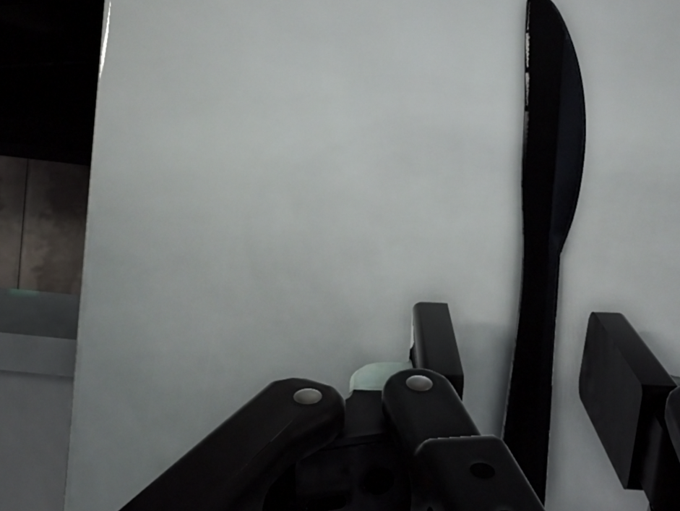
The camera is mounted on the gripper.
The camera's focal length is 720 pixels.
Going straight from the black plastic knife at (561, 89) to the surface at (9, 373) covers 11 inches.
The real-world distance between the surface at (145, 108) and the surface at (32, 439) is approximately 9 inches.
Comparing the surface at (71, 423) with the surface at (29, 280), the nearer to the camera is the surface at (71, 423).
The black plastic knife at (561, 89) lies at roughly 7 inches from the camera.
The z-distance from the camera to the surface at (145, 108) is 7 inches.
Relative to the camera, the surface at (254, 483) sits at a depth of 4 inches.
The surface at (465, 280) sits 7 inches from the camera.
